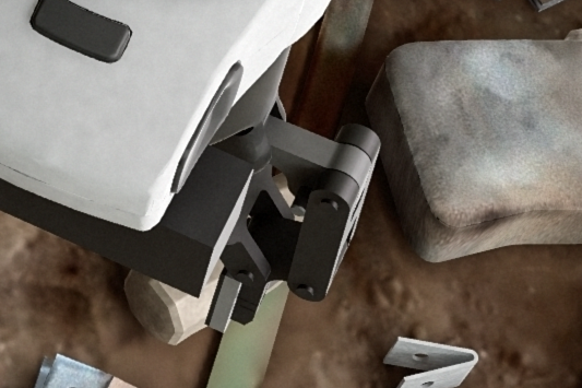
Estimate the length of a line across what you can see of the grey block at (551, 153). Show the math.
Actual size ≈ 11.0 cm
Edges: (538, 40), (563, 243)
Apparent size = √((563 - 538)² + (243 - 40)²) = 205 px
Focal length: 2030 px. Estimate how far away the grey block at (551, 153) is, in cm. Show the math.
Depth = focal length · actual size / apparent size = 2030 · 11.0 / 205 = 108.9 cm
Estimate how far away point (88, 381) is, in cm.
95.8
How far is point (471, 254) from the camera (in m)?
1.081
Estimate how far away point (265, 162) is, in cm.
55.5
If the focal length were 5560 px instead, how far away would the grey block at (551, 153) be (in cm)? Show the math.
Depth = focal length · actual size / apparent size = 5560 · 11.0 / 205 = 298.3 cm
